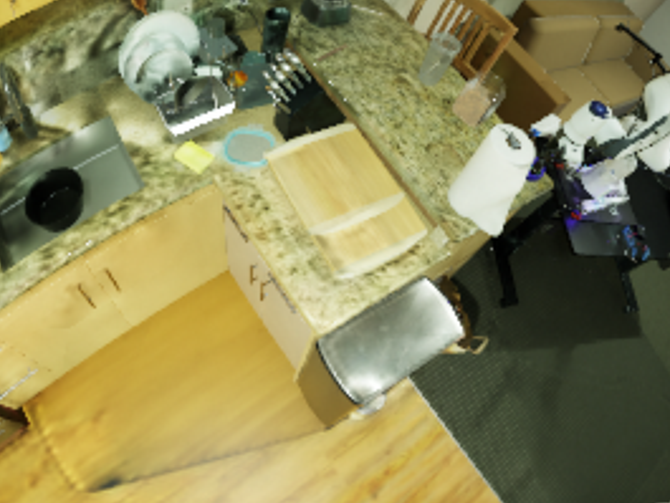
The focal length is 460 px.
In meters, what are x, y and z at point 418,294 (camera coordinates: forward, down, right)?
(1.523, 0.143, 0.279)

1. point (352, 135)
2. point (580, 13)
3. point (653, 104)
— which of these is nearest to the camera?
point (653, 104)

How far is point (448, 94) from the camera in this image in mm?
1556

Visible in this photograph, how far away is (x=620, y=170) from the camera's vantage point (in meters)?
1.562

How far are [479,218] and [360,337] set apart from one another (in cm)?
51.4

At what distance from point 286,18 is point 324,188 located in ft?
2.157

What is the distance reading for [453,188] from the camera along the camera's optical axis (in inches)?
51.13

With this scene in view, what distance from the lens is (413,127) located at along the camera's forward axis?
1.443 meters

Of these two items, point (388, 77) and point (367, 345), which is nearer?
point (367, 345)

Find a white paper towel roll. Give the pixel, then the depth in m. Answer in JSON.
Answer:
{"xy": [474, 195], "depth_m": 1.227}

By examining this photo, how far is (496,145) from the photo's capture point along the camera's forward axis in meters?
1.085

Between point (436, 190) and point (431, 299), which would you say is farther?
point (431, 299)

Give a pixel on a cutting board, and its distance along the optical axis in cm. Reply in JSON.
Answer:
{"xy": [345, 178], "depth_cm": 141.7}

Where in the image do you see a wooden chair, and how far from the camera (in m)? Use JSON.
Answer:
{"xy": [479, 8], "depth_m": 1.840}

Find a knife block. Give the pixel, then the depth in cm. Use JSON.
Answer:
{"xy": [312, 102], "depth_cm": 132.6}

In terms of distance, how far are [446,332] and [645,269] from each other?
214.9 cm

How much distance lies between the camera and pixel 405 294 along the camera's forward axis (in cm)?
151.5

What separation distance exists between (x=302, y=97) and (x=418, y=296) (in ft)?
2.444

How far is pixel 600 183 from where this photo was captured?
1665 mm

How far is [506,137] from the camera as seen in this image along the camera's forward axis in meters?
1.110

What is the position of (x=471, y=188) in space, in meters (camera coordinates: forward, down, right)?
(1.219, -0.179, 0.365)

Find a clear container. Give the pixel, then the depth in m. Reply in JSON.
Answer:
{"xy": [476, 97], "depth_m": 1.397}
